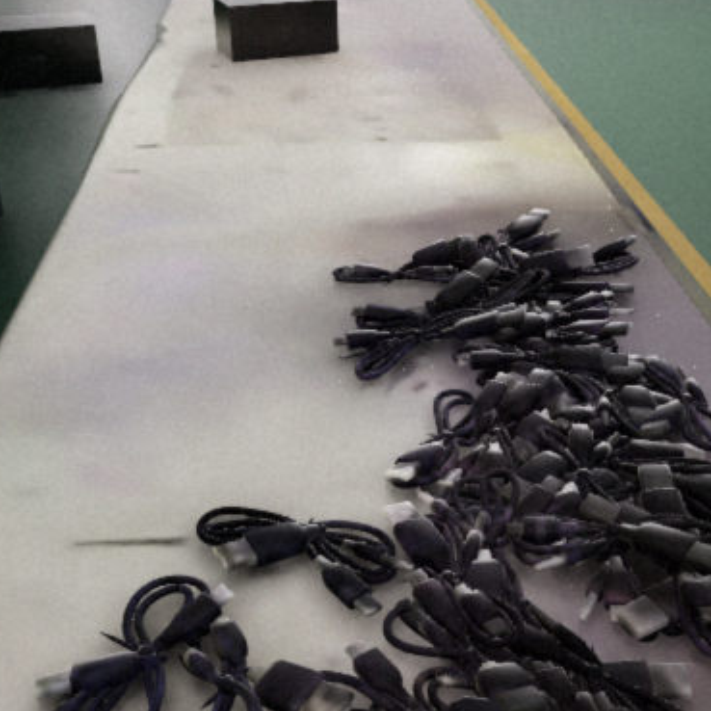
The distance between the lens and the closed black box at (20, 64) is 38 inches.
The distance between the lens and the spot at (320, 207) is 28 inches.
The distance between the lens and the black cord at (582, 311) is 21 inches.
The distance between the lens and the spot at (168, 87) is 39 inches.
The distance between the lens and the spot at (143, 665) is 13 inches.
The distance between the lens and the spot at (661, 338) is 21 inches.
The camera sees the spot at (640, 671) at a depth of 13 inches.
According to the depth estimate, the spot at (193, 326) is 22 inches from the camera.
